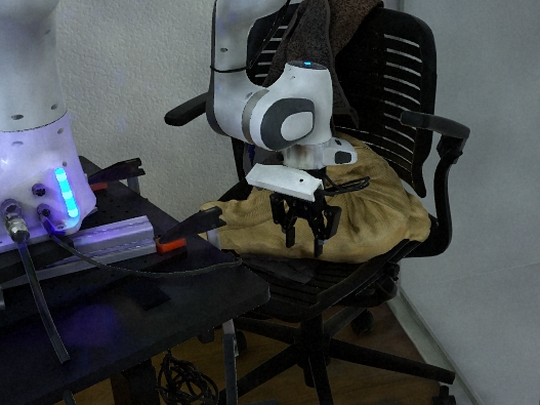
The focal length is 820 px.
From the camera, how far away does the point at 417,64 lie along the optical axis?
1.60 metres

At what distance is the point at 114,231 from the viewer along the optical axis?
1113mm

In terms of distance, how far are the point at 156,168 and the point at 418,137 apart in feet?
2.27

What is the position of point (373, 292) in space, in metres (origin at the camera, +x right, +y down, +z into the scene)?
(0.209, 0.182, 1.655)

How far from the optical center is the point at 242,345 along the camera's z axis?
211.6 centimetres

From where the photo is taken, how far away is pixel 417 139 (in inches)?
63.11

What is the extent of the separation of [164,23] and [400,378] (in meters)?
1.02

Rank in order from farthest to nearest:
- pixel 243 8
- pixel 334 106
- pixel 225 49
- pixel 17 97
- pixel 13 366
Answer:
pixel 334 106, pixel 225 49, pixel 243 8, pixel 17 97, pixel 13 366

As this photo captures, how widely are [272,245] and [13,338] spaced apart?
70.2cm

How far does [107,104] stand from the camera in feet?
6.21

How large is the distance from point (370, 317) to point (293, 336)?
32.6 cm

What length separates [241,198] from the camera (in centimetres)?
184.0

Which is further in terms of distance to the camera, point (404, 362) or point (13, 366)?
point (404, 362)

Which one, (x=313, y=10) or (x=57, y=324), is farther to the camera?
(x=313, y=10)

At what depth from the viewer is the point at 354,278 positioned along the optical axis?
1524 millimetres

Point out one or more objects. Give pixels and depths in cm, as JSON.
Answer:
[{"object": "black chair", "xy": [319, 341], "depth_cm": 184.2}]

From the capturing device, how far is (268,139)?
1.31m

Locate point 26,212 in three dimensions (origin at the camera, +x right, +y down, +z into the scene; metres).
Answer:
(-0.321, 0.013, 1.072)
